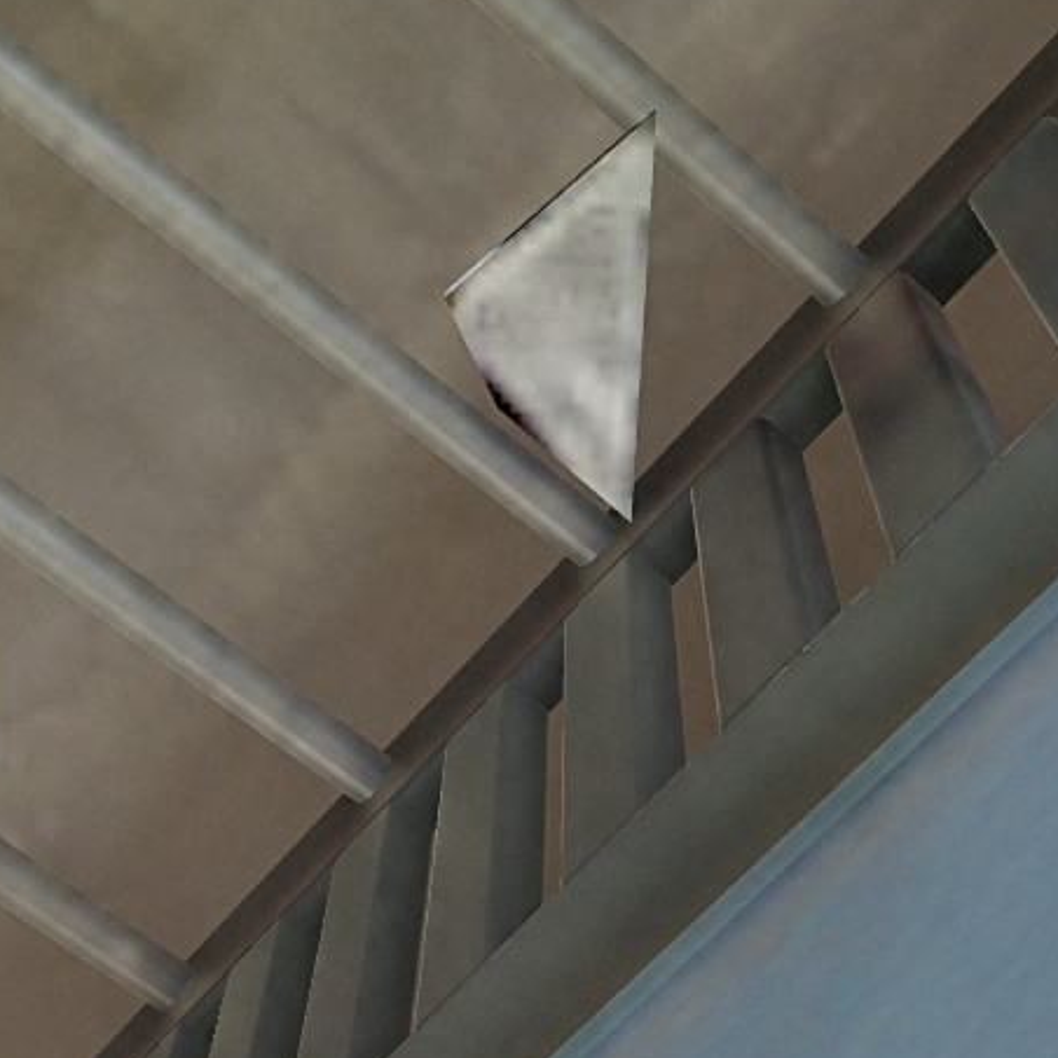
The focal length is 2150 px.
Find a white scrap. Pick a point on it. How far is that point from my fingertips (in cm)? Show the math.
Where the fingertips would meet: pixel (571, 535), depth ≈ 8.8 cm
White scrap: pixel (584, 392), depth ≈ 20.5 cm
Forward = object depth - fingertip depth = 20.5 - 8.8 = 11.7 cm
Right of the fingertips ≈ 0.3 cm
Down from the fingertips ≈ -2.1 cm
Total distance = √(forward² + right² + down²) = √(11.7² + 0.3² + (-2.1)²) = 11.9 cm
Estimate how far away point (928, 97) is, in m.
0.27
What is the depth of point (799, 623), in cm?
16.0
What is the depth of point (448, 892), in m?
0.19
